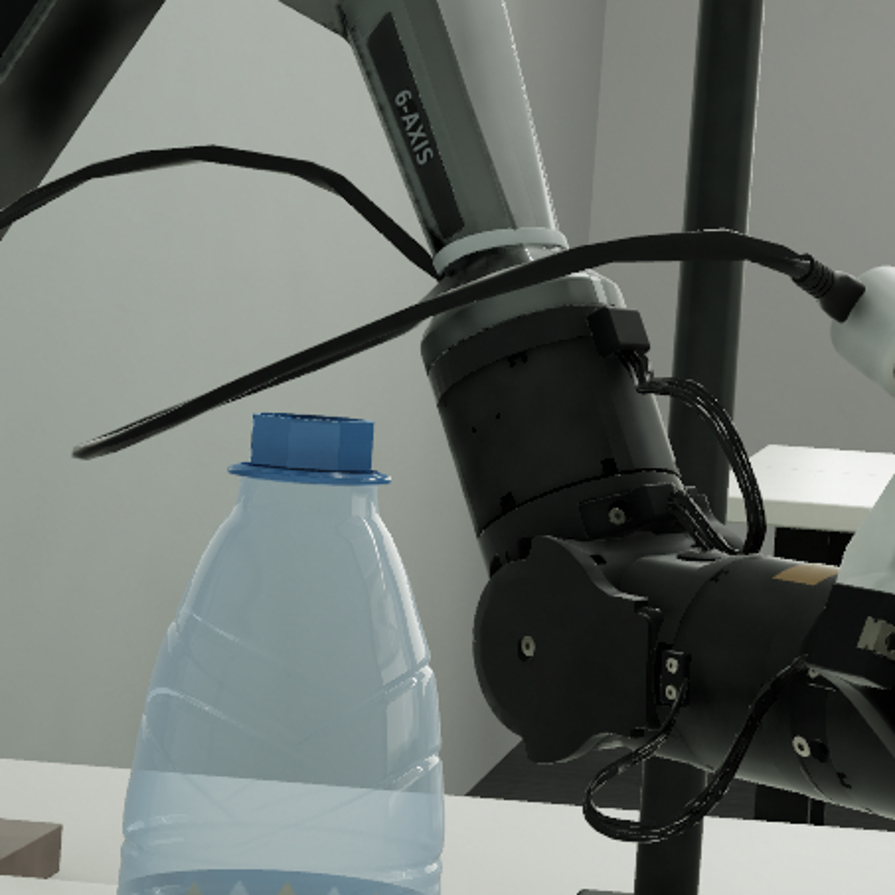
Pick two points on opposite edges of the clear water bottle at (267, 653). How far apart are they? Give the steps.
True size ≈ 5.4 cm
Opposite edges: (158, 653), (430, 653)
Size in pixels = 430 - 158 = 272 px
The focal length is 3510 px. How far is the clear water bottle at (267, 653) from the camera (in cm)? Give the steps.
Depth = focal length × true size / size in pixels = 3510 × 5.4 / 272 = 69.7 cm
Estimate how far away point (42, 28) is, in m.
1.049
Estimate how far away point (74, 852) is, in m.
1.342
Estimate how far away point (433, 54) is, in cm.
95.4
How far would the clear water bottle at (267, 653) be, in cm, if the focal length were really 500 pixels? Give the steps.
Depth = focal length × true size / size in pixels = 500 × 5.4 / 272 = 9.9 cm
